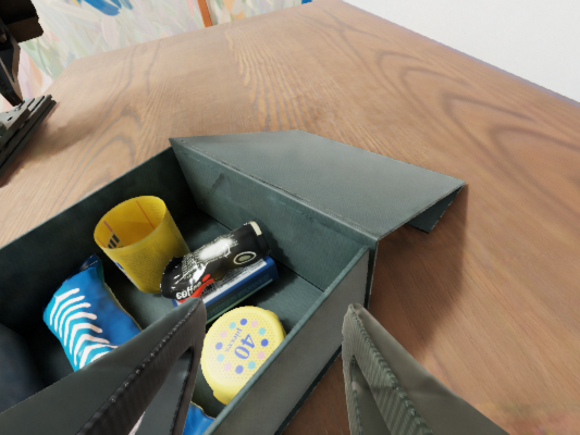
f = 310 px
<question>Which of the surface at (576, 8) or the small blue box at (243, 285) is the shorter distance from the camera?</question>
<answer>the small blue box at (243, 285)</answer>
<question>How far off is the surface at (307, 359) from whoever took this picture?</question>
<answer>Depth: 6.3 inches.</answer>
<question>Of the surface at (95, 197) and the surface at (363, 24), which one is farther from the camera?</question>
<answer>That's the surface at (363, 24).</answer>
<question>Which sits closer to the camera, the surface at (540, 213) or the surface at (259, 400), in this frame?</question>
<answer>Should be the surface at (259, 400).</answer>
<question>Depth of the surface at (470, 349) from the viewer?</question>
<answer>Close to 7.6 inches.</answer>
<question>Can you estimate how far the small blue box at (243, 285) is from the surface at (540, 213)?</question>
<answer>Close to 9.7 inches.</answer>
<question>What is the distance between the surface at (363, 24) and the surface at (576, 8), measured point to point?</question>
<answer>15.8 inches or so.</answer>
